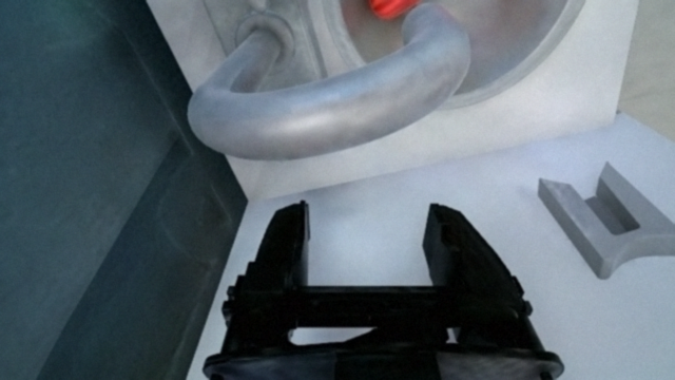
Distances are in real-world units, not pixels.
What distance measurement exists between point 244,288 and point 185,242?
0.213 m

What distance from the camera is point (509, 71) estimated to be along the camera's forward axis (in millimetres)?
238

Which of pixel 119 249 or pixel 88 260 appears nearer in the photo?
pixel 88 260

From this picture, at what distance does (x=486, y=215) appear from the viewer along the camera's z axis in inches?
8.63

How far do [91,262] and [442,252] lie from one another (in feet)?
0.627

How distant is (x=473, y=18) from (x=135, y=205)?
28.2 cm

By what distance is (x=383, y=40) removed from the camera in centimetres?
26.1

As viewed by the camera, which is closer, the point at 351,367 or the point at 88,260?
the point at 351,367

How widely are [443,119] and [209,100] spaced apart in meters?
0.196

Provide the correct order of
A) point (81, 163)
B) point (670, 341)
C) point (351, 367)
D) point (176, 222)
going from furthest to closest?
1. point (176, 222)
2. point (81, 163)
3. point (670, 341)
4. point (351, 367)

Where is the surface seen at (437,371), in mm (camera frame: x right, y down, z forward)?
(26, 47, 90)

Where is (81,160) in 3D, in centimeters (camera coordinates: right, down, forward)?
(-15.2, -1.7, 20.7)

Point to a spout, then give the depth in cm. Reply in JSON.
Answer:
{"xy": [380, 102], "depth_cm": 8.4}

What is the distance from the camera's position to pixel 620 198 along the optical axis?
18.4 cm

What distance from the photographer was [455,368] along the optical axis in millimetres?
98

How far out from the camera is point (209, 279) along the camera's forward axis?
31.7 cm

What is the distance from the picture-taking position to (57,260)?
0.177m

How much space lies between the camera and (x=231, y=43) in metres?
0.217
